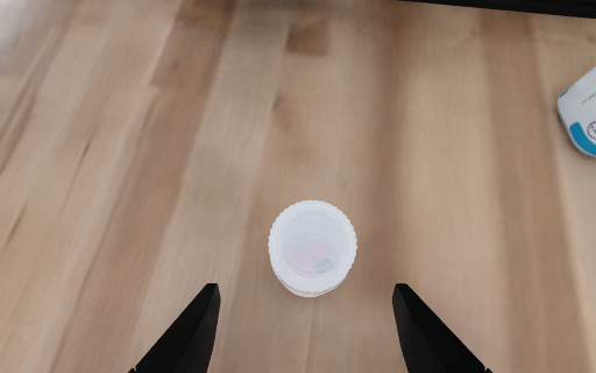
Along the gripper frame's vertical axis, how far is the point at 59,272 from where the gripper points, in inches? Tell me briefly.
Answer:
It's 1.3 inches down in the gripper's frame.
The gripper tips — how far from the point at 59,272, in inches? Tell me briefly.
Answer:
5.5 inches, roughly.
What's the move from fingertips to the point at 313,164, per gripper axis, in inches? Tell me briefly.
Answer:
You'd move 0.3 inches right, 0.2 inches up and 3.5 inches forward.
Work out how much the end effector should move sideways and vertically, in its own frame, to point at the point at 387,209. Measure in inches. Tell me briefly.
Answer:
Move the gripper 1.9 inches right and 0.4 inches down.
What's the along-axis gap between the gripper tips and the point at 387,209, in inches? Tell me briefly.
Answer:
Estimated 2.6 inches.
